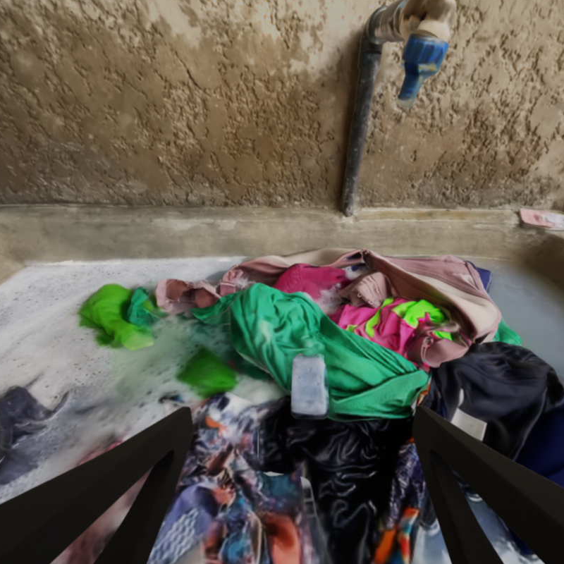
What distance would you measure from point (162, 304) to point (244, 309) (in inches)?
6.43

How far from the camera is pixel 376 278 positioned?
338 millimetres

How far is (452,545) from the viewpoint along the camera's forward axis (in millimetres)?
69

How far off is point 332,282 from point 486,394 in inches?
9.21

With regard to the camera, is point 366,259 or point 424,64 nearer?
point 424,64

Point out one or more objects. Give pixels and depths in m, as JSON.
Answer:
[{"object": "light blue soap bar", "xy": [310, 372], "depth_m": 0.243}, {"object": "lime green garment", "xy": [123, 328], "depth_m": 0.363}, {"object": "emerald green garment", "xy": [381, 377], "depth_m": 0.240}]

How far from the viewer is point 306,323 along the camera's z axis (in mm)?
307

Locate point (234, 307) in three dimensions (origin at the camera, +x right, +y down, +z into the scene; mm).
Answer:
(-52, 33, 309)

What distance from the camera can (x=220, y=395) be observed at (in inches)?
11.06

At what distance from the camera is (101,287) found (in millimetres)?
425

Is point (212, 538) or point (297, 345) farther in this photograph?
point (297, 345)

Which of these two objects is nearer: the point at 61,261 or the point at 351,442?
the point at 351,442

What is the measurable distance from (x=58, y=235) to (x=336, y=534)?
1.856 feet

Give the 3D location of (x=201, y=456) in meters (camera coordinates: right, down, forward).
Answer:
(-0.068, 0.156, 0.233)

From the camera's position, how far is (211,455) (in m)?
0.235

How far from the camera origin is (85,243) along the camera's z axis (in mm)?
479

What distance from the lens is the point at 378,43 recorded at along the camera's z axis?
30.5cm

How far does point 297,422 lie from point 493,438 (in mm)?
175
